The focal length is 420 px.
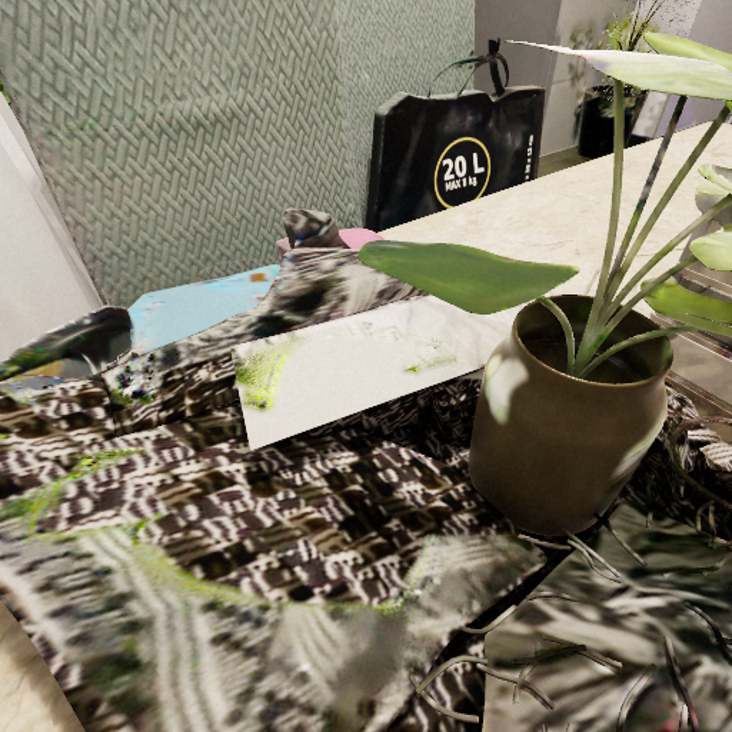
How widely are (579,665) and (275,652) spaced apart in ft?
0.467

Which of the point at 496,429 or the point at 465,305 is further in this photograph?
the point at 496,429

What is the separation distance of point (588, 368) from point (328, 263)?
20.8cm

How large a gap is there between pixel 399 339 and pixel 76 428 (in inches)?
9.62

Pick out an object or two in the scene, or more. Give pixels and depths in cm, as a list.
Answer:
- potted plant [575, 362]: 23.2 cm
- black tote bag [465, 147]: 99.9 cm

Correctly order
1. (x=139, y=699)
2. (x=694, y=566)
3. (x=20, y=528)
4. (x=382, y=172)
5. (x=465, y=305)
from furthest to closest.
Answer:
1. (x=382, y=172)
2. (x=20, y=528)
3. (x=694, y=566)
4. (x=139, y=699)
5. (x=465, y=305)

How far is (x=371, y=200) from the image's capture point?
1000mm

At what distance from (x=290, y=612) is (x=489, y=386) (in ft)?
0.528

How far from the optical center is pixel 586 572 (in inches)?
8.97

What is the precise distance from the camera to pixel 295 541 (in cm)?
23.9

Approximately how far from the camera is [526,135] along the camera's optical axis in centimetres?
103.5

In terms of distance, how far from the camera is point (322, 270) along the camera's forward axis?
1.115ft

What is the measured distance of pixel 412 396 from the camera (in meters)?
0.309

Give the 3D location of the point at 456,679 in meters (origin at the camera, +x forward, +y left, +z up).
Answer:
(0.228, -0.049, -0.171)

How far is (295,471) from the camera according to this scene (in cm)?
27.3

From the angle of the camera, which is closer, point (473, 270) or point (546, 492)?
point (473, 270)

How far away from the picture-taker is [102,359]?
1.260ft

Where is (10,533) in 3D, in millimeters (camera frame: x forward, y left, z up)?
(253, 214, -101)
